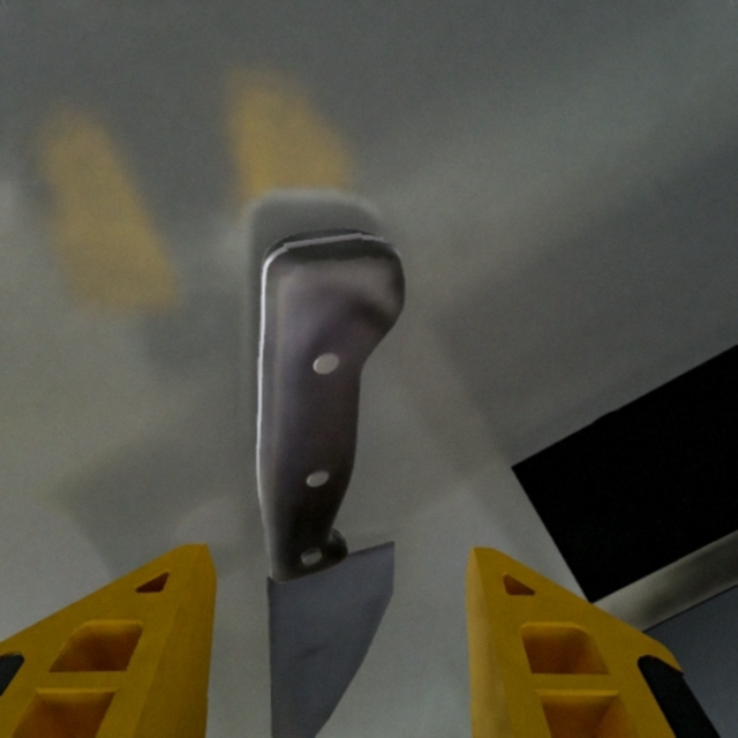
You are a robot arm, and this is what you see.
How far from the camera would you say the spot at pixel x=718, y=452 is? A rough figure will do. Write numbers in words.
seventeen centimetres
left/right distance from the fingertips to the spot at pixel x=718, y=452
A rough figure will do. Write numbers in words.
ten centimetres to the right
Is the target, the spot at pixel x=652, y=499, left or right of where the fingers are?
right
